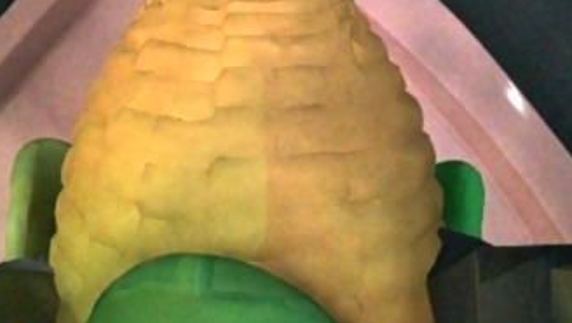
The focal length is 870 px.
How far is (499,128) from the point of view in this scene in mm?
210

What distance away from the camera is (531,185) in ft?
0.703

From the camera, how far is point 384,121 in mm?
71

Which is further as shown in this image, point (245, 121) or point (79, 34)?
point (79, 34)

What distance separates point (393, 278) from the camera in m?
0.071

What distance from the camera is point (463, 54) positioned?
8.08 inches

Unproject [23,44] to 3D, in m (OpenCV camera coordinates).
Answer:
(-0.062, -0.028, 0.207)

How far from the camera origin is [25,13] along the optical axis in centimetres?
20.3

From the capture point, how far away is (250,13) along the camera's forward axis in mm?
69

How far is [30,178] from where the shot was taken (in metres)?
0.090

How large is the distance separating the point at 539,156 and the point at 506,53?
2.7 centimetres

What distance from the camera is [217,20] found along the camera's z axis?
69 millimetres

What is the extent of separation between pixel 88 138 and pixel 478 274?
0.109 ft

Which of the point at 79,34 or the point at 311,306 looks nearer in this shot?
the point at 311,306

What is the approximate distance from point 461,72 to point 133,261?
150 millimetres

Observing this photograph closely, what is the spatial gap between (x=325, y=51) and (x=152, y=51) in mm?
14

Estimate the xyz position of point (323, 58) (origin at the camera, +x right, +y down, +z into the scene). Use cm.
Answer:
(0.3, -0.8, 7.0)

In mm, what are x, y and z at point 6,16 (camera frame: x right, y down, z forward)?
(-66, -34, 203)

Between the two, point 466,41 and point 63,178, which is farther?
point 466,41
